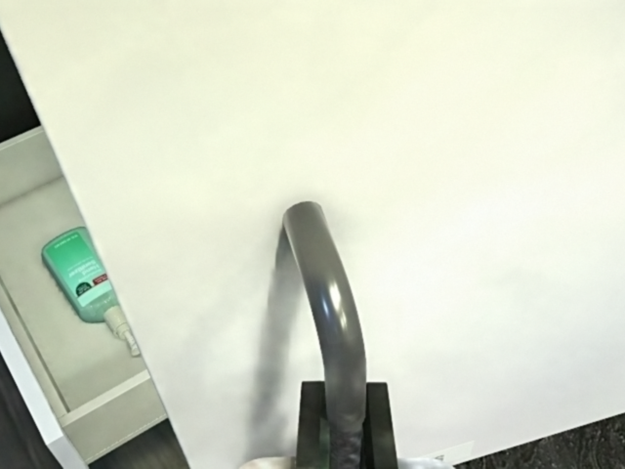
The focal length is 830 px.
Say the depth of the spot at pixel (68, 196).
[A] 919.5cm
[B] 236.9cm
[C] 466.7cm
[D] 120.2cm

D

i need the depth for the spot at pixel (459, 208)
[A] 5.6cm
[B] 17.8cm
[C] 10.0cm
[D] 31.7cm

B

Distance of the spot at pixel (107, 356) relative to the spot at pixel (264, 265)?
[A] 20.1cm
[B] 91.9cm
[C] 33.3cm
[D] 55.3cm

B

